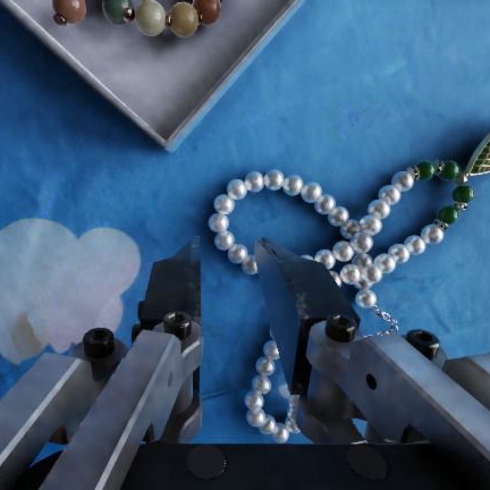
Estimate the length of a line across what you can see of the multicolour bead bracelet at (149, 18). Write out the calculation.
Real size ≈ 3.8 cm
Edges: (106, 18), (217, 18)
Size in the image = 217 − 106 = 111 px
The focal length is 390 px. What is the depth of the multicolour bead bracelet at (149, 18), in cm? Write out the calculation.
Distance from the camera = focal length × real size / size in the image = 390 × 3.8 / 111 = 13.4 cm
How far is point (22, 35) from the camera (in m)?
0.147
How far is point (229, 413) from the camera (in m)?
0.176
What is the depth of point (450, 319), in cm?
17.1
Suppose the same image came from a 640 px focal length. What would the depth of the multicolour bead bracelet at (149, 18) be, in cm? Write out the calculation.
Distance from the camera = focal length × real size / size in the image = 640 × 3.8 / 111 = 21.9 cm
